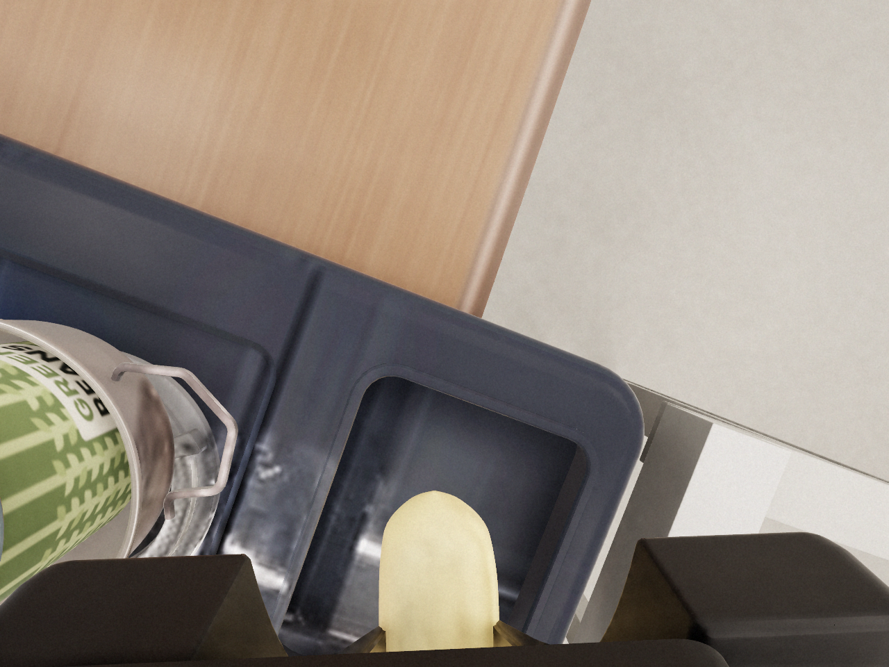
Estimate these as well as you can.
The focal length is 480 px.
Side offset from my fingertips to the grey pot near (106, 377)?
8.6 centimeters to the left to line up with the grey pot near (106, 377).
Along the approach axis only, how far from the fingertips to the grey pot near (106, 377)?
Still 1.5 centimeters.
